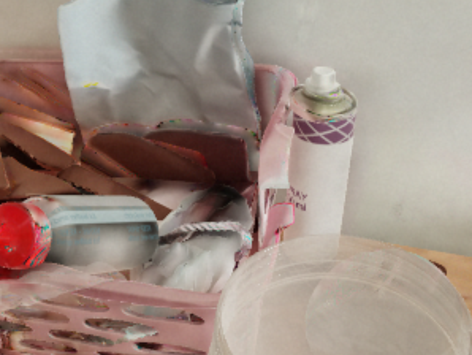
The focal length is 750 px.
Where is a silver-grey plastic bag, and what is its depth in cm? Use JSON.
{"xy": [132, 76], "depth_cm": 60.3}
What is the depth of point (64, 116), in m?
0.651
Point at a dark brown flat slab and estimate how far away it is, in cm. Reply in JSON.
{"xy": [113, 151], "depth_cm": 63.3}
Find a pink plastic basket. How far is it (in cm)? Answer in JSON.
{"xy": [32, 89], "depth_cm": 64.3}
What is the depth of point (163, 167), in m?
0.626
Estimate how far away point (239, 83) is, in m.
0.576
